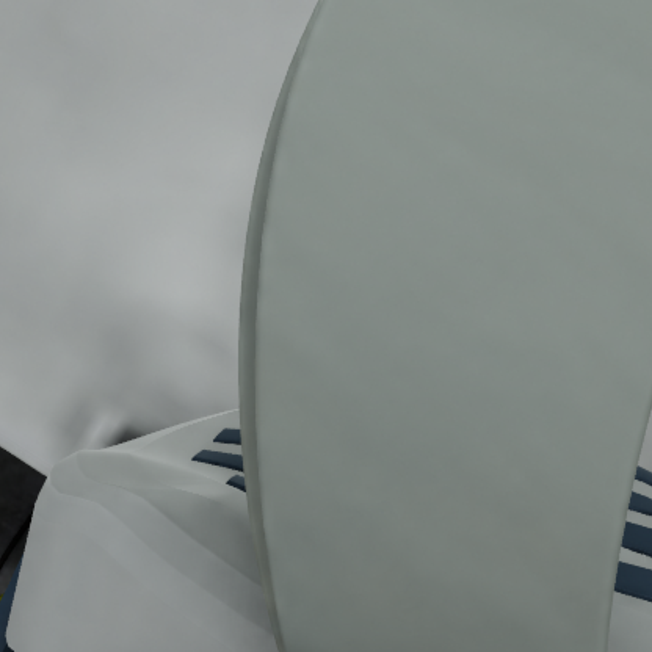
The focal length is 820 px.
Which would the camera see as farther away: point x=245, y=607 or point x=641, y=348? Point x=245, y=607
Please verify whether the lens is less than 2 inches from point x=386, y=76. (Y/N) N
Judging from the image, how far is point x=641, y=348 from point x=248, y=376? ~1.9 inches
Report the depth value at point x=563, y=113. ~3.0 inches
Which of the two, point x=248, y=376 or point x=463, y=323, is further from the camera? Point x=248, y=376
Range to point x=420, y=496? ~3.4 inches
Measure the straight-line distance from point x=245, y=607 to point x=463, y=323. ~2.9 inches
